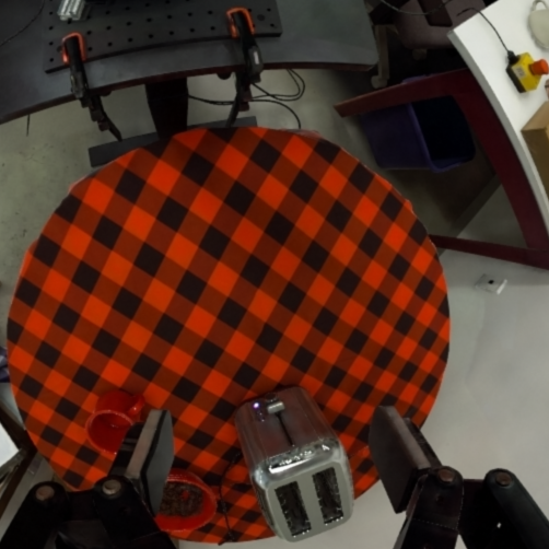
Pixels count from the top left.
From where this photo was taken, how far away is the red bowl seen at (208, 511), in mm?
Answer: 580 millimetres.
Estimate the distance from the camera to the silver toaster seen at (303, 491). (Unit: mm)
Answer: 459 millimetres.
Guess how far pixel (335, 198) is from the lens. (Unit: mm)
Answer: 592 millimetres.
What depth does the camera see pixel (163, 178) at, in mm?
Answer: 516 millimetres.
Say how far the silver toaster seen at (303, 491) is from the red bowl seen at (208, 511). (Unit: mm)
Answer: 257 millimetres.
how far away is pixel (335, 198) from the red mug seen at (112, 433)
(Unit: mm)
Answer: 572 millimetres.
